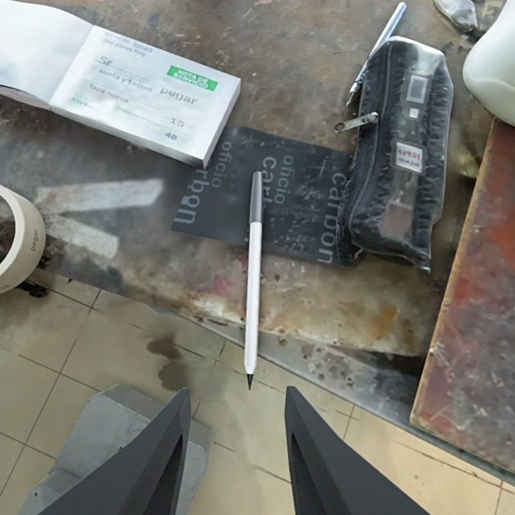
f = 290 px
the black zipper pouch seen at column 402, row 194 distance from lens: 9.0 inches
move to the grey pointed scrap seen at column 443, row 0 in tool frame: right: 8.1 inches, up: 9.3 inches and forward: 11.5 inches
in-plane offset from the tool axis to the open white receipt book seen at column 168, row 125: left: 2.6 inches and up: 4.5 inches
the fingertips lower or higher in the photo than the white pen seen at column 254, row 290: lower
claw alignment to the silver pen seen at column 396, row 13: right: 6.0 inches and up: 8.7 inches
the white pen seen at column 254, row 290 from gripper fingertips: 5.3 inches
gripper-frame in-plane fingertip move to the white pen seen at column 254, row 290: right: 0.4 inches and down: 0.7 inches
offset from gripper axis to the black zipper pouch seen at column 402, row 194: right: 5.0 inches and up: 2.3 inches
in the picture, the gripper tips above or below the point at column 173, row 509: above
